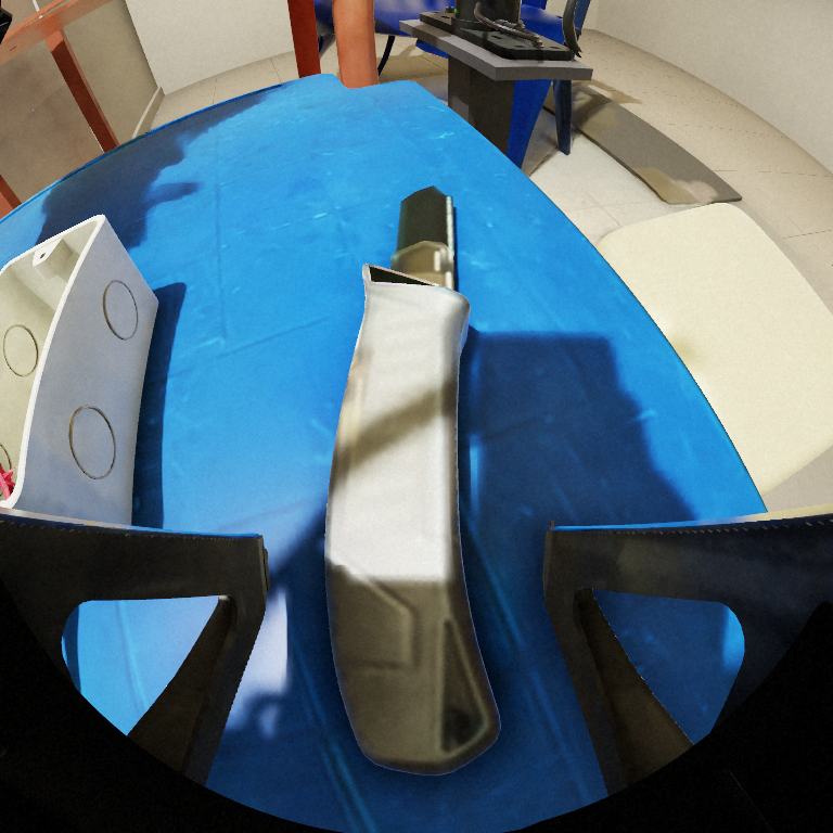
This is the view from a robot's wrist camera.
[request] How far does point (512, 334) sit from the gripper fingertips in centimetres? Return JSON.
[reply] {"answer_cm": 7.8}
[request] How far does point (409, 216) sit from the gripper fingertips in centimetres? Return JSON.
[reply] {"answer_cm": 12.2}
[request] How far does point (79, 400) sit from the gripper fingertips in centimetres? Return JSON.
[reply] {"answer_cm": 9.5}
